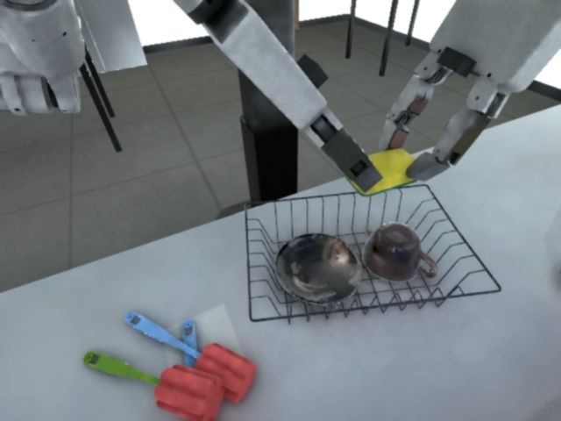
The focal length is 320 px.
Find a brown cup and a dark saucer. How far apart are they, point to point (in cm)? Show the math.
Brown cup: at (380, 255), depth ≈ 55.1 cm
Dark saucer: at (316, 264), depth ≈ 59.5 cm
Offset in the image plane ≈ 11.0 cm
Depth offset = 59.5 - 55.1 = 4.4 cm
Straight-line distance = √(offset in the image plane² + depth offset²) = √(11.0² + 4.4²) = 11.8 cm
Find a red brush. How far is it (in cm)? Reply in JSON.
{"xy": [189, 397], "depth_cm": 38.6}
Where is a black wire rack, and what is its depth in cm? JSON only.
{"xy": [248, 268], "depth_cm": 50.6}
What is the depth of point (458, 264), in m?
0.60
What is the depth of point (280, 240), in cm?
65.6
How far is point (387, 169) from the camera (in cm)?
51.2
